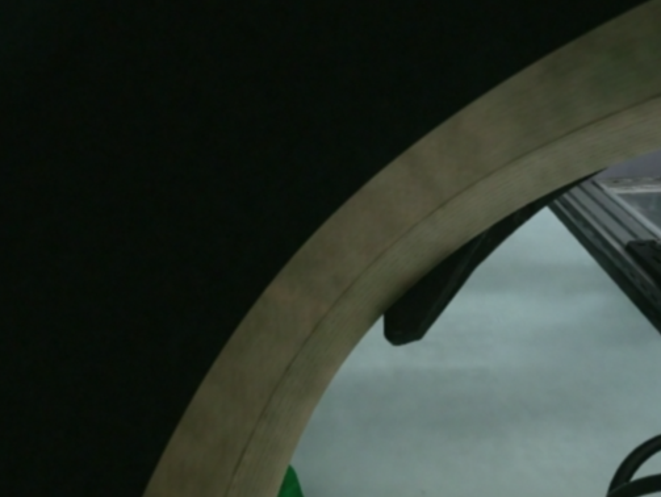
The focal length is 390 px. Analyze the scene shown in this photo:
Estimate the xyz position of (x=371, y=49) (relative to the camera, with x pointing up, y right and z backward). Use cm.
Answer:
(3.4, 0.7, -6.7)

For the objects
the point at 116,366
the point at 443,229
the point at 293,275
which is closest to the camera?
the point at 116,366

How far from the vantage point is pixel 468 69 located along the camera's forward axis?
7.3cm

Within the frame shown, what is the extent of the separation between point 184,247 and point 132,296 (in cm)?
1.3

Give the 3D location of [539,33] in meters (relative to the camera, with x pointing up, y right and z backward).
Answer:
(0.037, 0.036, -0.068)

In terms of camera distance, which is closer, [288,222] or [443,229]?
[288,222]

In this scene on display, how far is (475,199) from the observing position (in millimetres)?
112

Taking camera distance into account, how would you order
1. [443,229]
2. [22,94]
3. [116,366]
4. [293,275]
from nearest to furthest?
[22,94] < [116,366] < [293,275] < [443,229]

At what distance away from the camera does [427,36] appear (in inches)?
2.65

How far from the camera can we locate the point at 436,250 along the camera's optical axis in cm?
14.0

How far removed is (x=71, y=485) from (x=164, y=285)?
37 millimetres

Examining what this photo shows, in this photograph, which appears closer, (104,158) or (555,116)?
(104,158)

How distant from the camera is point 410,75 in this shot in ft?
0.237

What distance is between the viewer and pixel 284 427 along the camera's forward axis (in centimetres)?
12.2

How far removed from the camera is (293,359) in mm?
107

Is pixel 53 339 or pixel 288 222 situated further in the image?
pixel 288 222

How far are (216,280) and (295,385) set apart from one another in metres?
0.050

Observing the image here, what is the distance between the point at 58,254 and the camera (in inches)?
2.36

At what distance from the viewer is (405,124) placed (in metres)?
0.080

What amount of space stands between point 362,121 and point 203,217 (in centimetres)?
3.6

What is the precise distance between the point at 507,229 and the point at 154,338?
0.141 meters

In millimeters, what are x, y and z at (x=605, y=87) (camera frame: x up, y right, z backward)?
(32, 54, -78)

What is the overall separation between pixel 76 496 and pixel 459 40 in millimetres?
103
